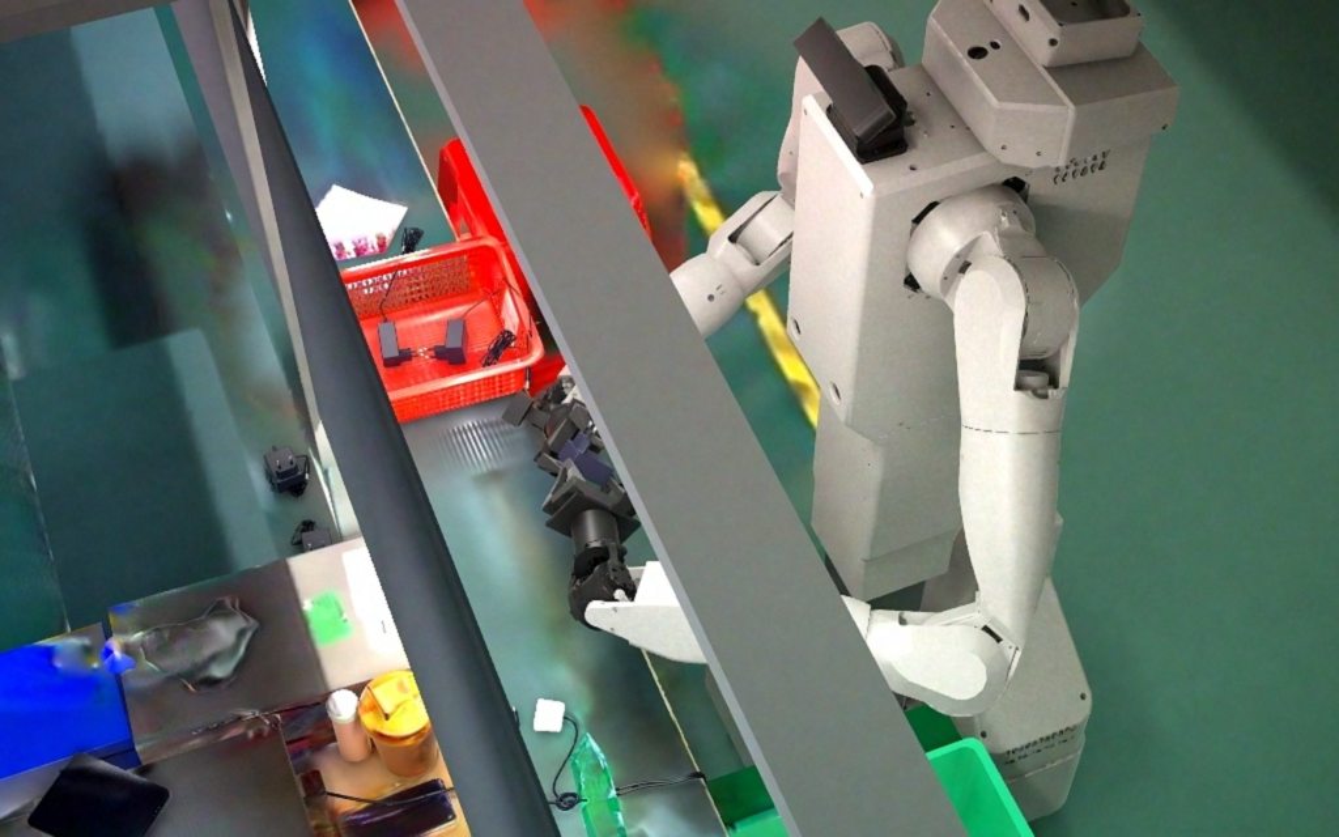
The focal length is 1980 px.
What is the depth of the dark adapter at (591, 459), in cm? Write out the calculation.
True size ≈ 6.9 cm
Opposite edges: (574, 438), (607, 479)
Size in the image = sqrt((607 - 574)^2 + (479 - 438)^2) = 53 px
Depth = focal length * true size / size in the image = 1980 * 6.9 / 53 = 257.8 cm
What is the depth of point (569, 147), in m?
1.831
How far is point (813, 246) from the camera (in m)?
2.448
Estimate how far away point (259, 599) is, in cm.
260.4
